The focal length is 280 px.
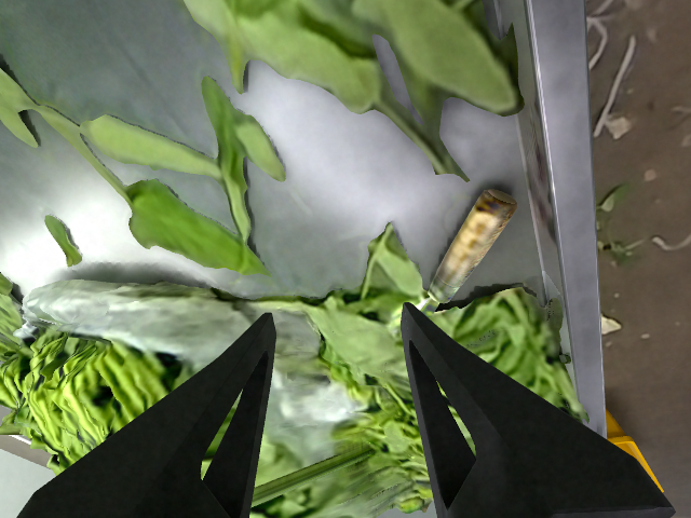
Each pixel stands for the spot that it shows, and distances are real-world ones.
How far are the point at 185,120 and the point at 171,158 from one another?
0.035m

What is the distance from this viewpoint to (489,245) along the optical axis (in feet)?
0.684

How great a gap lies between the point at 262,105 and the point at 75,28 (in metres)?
0.128

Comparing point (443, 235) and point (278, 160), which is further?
point (443, 235)

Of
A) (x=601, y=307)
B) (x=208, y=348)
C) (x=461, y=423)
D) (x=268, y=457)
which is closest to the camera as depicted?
(x=208, y=348)

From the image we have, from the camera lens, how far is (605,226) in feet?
3.211

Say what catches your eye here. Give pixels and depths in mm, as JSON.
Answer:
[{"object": "scattered leaf", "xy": [163, 216], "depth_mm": 263}, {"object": "knife", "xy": [446, 284], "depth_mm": 237}, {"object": "scattered green leaves", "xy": [293, 43], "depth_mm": 167}]

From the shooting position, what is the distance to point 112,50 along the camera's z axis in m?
0.189

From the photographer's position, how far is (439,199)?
0.714ft

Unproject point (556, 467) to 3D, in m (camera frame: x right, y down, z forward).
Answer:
(0.033, 0.033, 0.044)

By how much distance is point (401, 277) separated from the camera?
26.1 cm

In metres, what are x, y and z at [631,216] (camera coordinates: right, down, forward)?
(0.959, -0.143, 0.947)

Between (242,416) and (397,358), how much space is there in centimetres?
24.8

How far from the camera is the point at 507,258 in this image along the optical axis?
240 millimetres

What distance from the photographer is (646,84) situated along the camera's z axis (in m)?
0.743

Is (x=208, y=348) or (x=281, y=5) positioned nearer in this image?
(x=281, y=5)

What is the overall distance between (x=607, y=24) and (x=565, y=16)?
2.987ft

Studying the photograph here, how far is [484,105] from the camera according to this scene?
0.168m
